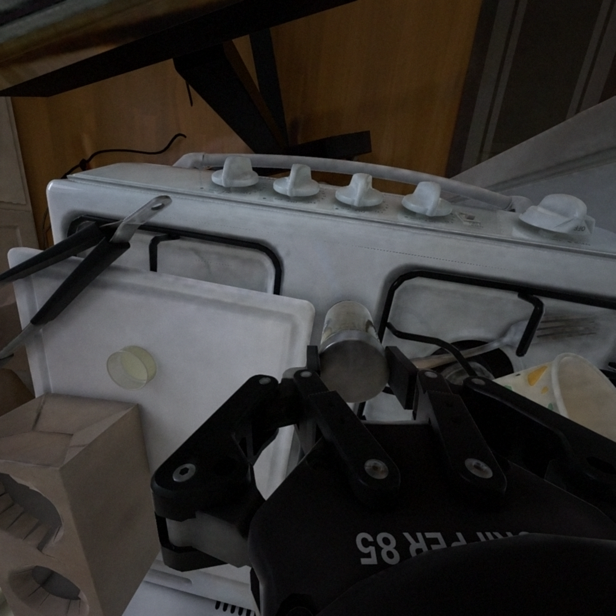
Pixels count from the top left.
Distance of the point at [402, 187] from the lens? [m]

1.034 meters

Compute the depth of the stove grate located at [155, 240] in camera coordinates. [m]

0.226 meters

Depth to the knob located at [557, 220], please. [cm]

23.7 centimeters

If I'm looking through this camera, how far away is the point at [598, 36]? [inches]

33.2 inches

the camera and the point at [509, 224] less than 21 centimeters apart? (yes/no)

no

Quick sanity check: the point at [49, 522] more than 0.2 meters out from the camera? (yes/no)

yes

